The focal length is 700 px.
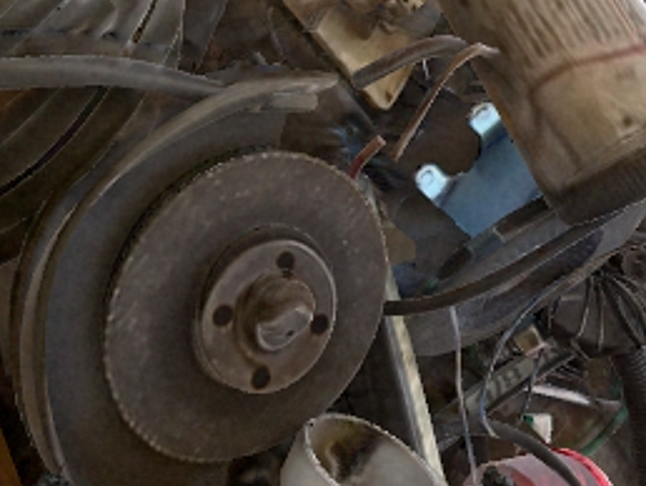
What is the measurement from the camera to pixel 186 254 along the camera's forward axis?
173mm

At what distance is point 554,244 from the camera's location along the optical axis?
0.226 metres

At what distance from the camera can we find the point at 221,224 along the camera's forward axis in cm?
17.6

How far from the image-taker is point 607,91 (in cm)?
20.6

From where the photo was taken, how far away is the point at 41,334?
0.144 metres

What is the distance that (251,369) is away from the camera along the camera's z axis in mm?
188

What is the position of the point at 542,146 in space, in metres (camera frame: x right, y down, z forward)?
(0.066, -0.031, 0.221)

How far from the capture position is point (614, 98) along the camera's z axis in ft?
0.676

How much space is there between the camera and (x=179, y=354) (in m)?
0.182

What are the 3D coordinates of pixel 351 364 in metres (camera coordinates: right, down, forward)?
(0.007, 0.034, 0.219)

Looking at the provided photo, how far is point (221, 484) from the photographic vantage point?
0.672 feet

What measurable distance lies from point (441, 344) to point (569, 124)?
13.6 centimetres

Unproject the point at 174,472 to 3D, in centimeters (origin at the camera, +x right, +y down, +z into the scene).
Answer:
(-4.0, 5.8, 19.3)
